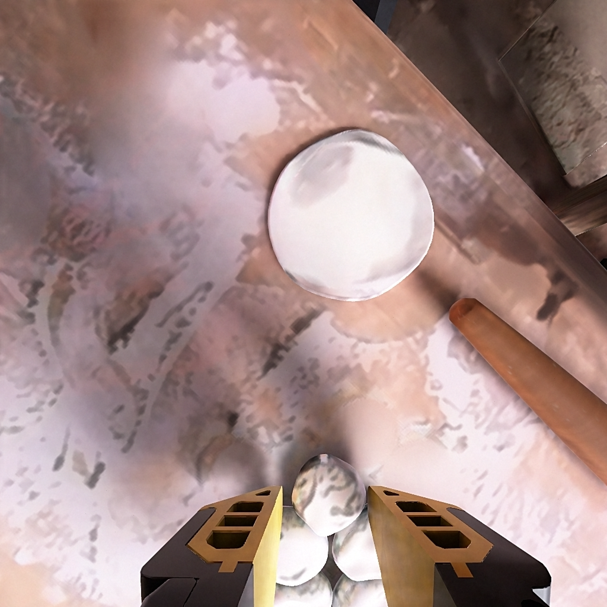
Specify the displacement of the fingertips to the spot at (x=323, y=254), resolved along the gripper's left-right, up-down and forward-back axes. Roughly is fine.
Left 0 inches, up 4 inches and forward 0 inches.
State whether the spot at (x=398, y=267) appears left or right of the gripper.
Right.
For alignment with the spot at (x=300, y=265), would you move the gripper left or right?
Left.
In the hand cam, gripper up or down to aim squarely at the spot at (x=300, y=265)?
Up.
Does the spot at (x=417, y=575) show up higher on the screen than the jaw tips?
No.
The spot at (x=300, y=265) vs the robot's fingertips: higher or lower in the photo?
Higher.
